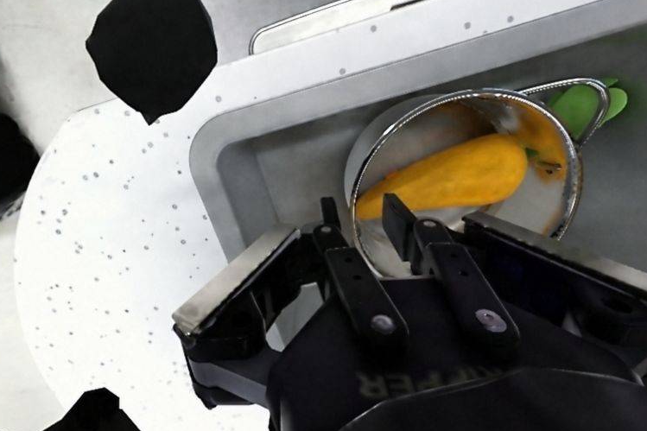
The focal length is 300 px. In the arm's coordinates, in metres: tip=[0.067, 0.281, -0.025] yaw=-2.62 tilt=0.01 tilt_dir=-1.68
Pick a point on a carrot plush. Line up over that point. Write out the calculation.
Carrot plush: at (472, 180)
Going straight down, the gripper lands at: (347, 187)
Offset right in the picture ≈ 0.073 m
Offset up in the picture ≈ 0.007 m
Picture right, in the arm's axes = (cos(yaw), sin(yaw)) = (cos(-2.62), sin(-2.62)) = (-0.867, -0.498)
Picture up, in the arm's axes = (-sin(yaw), cos(yaw)) = (0.498, -0.867)
Move = offset right · picture right + offset up · picture up = 0.073 · (-0.867, -0.498) + 0.007 · (0.498, -0.867) = (-0.060, -0.042) m
Goal = tip + move = (0.067, 0.281) + (-0.060, -0.042) = (0.007, 0.239) m
Distance to move = √((-0.060)² + (-0.042)²) = 0.073 m
Lined up before moving (within 0.02 m)? 0.073 ≥ 0.02, so no
